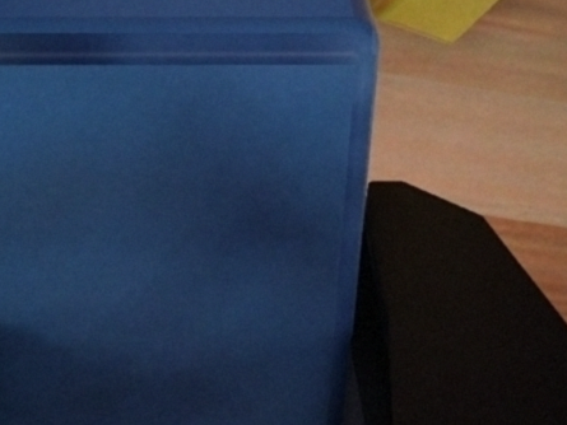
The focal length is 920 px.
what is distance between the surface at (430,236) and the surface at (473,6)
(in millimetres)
approx 70 mm

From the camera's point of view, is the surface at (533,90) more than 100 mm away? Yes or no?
Yes

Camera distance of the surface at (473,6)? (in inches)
Maybe 5.1 in.

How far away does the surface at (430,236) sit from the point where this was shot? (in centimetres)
I'd say 6.9 cm.

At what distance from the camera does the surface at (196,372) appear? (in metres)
0.061 m or so.

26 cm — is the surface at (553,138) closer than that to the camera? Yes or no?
Yes

